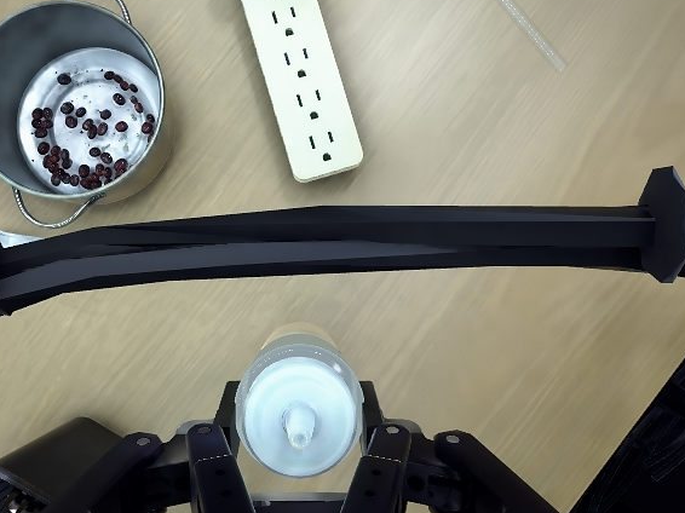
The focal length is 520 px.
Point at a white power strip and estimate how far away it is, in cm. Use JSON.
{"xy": [315, 138], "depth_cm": 34.3}
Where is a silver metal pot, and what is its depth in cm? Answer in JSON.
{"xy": [93, 44], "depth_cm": 35.9}
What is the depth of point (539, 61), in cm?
37.3
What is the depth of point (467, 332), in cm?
36.7
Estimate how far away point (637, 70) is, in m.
0.374
